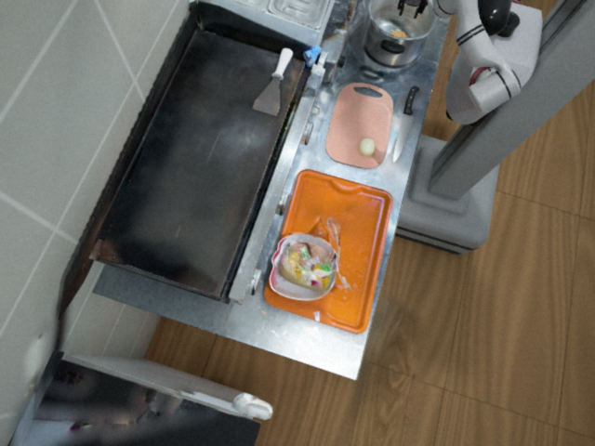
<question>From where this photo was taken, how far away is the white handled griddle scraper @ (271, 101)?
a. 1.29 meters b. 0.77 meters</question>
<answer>a</answer>
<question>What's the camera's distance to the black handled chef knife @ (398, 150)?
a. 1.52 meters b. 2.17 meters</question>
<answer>a</answer>
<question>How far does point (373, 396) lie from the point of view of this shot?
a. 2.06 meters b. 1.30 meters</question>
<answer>a</answer>
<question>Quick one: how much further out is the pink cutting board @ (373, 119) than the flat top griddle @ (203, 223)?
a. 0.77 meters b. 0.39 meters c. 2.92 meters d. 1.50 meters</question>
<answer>b</answer>
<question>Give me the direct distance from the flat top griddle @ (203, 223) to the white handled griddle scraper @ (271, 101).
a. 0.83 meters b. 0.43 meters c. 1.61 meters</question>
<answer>b</answer>
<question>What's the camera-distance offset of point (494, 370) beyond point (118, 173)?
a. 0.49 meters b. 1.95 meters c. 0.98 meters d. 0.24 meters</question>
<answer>c</answer>
